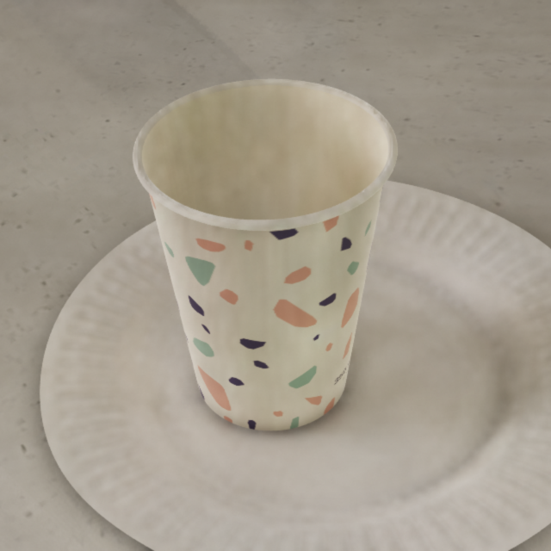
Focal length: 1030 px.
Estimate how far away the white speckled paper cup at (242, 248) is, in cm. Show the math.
Real span ≈ 12.6 cm
Endpoints: (207, 405), (282, 79)
Apparent span = √((282 - 207)² + (405 - 79)²) = 335 px
Distance from the camera = focal length × real span / apparent span = 1030 × 12.6 / 335 = 38.7 cm
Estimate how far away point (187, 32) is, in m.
0.654
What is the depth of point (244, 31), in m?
0.652
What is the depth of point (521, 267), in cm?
44.3
